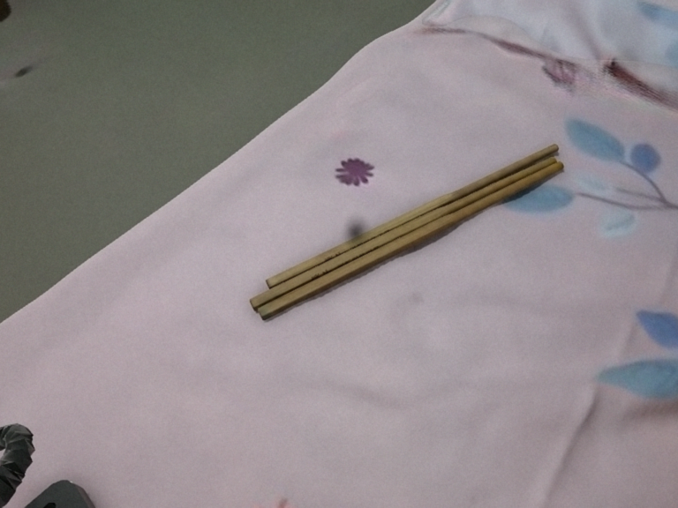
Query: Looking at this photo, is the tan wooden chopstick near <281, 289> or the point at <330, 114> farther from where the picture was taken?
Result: The point at <330, 114>
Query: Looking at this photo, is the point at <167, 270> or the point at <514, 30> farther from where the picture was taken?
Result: The point at <514, 30>
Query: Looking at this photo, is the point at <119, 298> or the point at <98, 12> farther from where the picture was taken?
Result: The point at <98, 12>
